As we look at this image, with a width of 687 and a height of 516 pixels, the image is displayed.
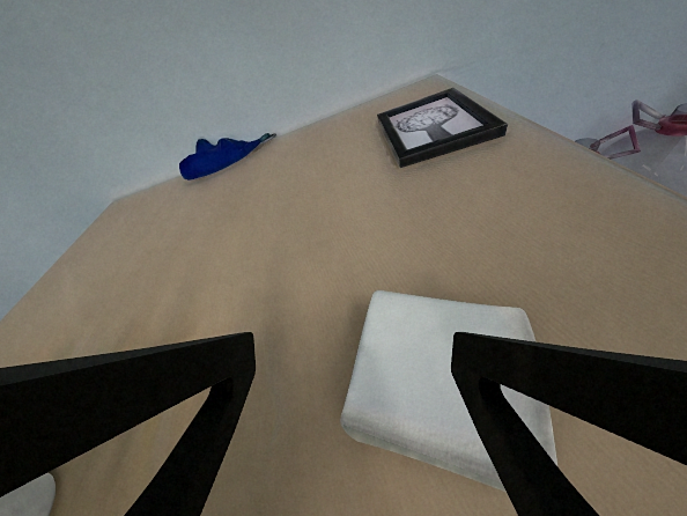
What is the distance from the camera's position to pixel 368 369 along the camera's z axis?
0.144 m

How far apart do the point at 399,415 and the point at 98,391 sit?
13.4 cm

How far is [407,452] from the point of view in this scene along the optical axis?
11.5 cm

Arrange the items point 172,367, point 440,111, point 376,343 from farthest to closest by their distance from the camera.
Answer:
1. point 440,111
2. point 376,343
3. point 172,367

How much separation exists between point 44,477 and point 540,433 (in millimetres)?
399

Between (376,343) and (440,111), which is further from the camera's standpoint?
(440,111)

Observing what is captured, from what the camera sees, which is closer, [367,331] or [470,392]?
[470,392]

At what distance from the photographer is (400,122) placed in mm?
456

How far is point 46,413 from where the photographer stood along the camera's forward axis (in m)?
0.023

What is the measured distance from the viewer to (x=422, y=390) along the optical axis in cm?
12.9

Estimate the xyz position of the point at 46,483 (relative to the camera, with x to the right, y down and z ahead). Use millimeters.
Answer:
(-271, 205, 201)

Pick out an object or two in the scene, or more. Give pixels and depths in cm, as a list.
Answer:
- blue cloth (208, 159): 60.5 cm

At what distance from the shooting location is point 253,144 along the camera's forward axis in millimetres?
615

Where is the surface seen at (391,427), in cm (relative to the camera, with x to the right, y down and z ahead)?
(2.5, 9.2, 12.0)

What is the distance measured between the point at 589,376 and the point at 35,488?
0.389m

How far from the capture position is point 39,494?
0.191 metres

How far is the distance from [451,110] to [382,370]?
0.478m

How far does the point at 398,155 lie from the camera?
36.5 centimetres
